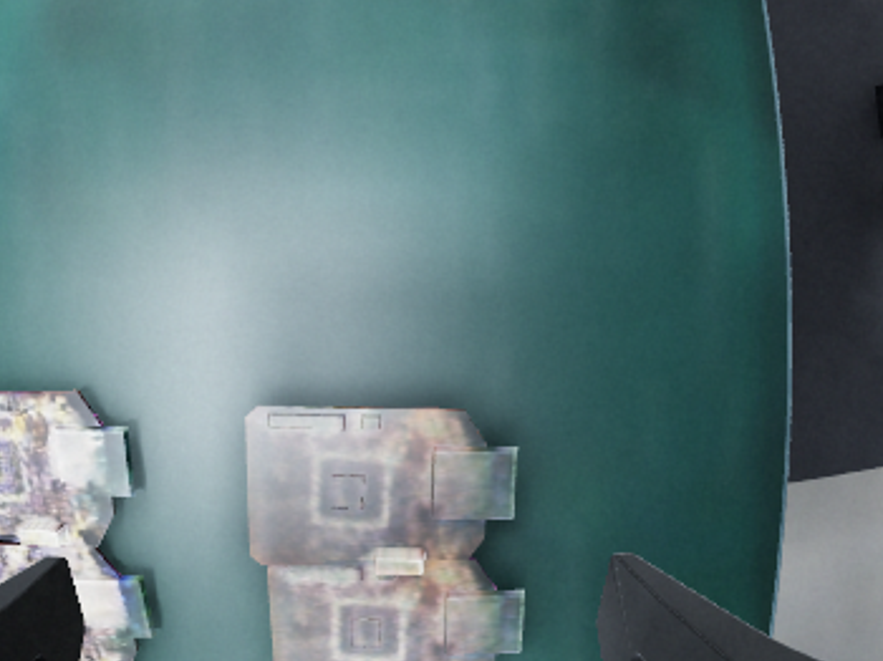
Query: What's the distance to the circuit board at column 301, row 478 from the camera position? Answer in m. Leave out the unit.
Result: 0.179
Query: 0.07 meters: is the circuit board at column 301, row 478 wider than that? (Y/N)
Result: N
Query: How long is the circuit board at column 301, row 478 in actual size? Answer in m. Leave out the unit.
Result: 0.062
